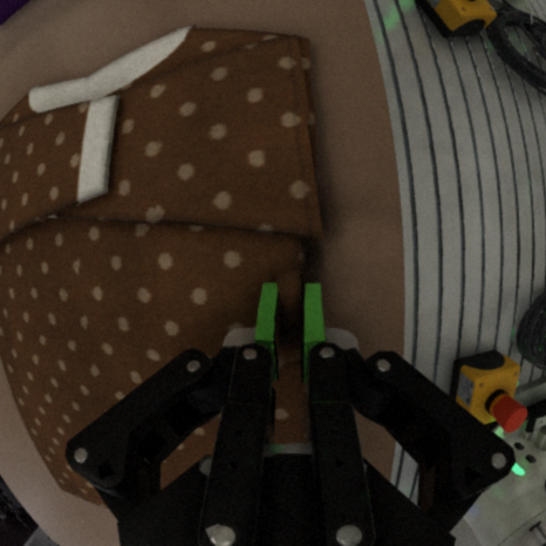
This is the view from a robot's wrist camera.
[request] Is the emergency stop button near [490, 393] rightward of where the gripper currently is? Write 1 for yes and 0 for no.
[reply] 1
[request] Camera frame question: should the TCP go up or down to point at the emergency stop button near [490, 393]?
[reply] down
